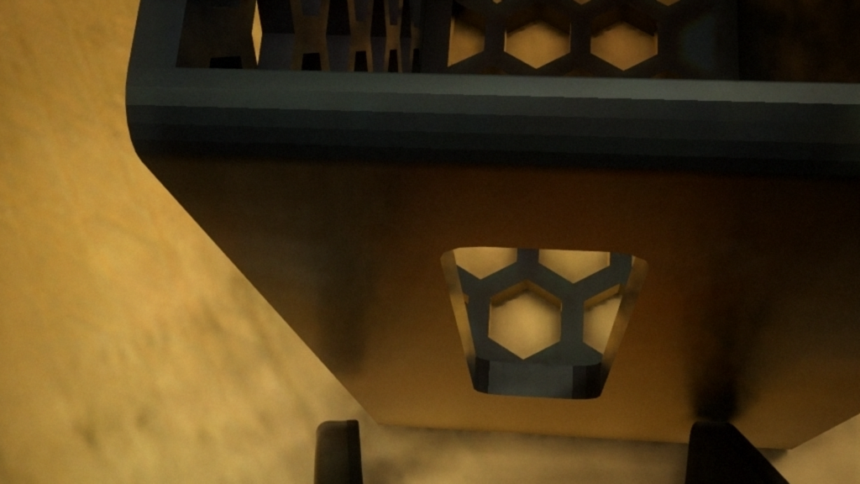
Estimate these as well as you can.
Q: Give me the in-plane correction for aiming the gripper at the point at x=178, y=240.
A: left 63 millimeters, up 26 millimeters
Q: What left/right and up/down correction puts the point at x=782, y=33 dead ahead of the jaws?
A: right 45 millimeters, up 70 millimeters
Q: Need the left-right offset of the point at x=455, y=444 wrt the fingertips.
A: left 8 millimeters
